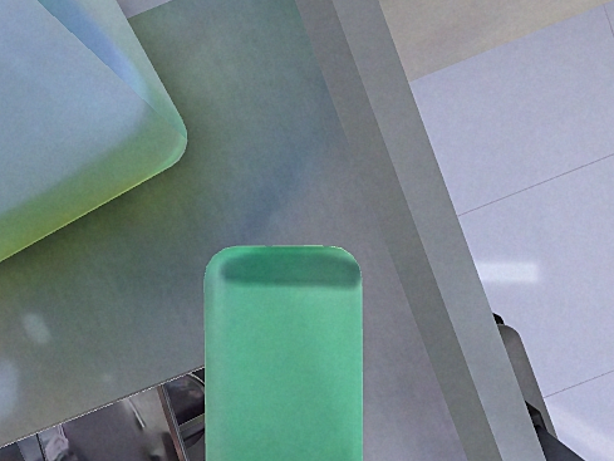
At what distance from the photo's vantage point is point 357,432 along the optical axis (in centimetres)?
11.2

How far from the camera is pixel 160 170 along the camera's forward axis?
0.23 metres

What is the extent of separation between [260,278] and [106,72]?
0.08 metres

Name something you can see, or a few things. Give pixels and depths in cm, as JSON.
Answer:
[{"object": "green scrub brush", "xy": [303, 411], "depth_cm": 11.1}]

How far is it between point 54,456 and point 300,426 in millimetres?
588

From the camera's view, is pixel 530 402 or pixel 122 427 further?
pixel 530 402

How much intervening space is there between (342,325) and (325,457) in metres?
0.04

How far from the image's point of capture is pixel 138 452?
0.44 metres

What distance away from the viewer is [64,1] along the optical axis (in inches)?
3.75

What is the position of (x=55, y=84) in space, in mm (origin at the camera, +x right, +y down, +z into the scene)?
(-68, -39, 101)

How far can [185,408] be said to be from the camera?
1.752 feet

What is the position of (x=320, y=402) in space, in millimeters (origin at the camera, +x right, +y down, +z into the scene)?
(3, 50, 112)

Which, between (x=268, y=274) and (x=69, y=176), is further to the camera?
(x=69, y=176)

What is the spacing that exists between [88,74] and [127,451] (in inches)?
18.98

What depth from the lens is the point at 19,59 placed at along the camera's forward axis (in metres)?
0.09

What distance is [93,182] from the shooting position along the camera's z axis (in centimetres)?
18.7

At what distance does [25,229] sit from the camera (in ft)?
0.65

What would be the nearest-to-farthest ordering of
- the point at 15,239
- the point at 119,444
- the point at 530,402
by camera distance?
the point at 15,239
the point at 119,444
the point at 530,402
